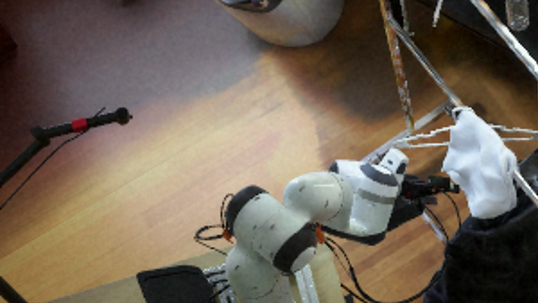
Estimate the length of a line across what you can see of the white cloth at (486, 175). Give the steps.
Physical size ≈ 25.4 cm
Opposite edges: (454, 127), (509, 209)
Size in the image = √((509 - 454)² + (209 - 127)²) = 99 px
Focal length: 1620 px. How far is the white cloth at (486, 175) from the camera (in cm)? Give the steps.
Distance = focal length × physical size / size in the image = 1620 × 25.4 / 99 = 415.6 cm
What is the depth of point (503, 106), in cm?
508.6
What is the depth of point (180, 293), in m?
3.979
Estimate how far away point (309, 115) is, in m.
5.131
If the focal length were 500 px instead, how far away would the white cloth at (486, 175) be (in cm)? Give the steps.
Distance = focal length × physical size / size in the image = 500 × 25.4 / 99 = 128.3 cm
